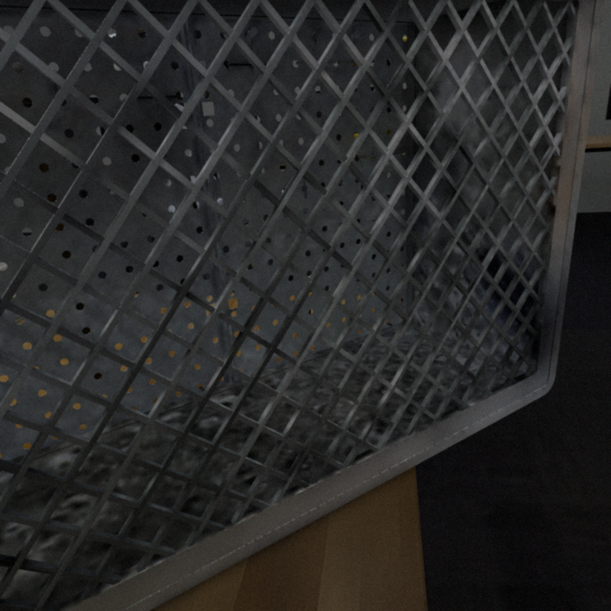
> What's the distance from my viewpoint to pixel column 540, row 483 (centimeters)? Just the number.
139.8
> What's the camera's distance to pixel column 599, row 565 (centimeters)? Just the number.
114.1
> Need depth of pixel column 575, row 515 from the camera. (in centimeters) Just the number.
128.4
> Distance of pixel column 68, row 517 from the lens (centimeters)? Just the number.
37.7
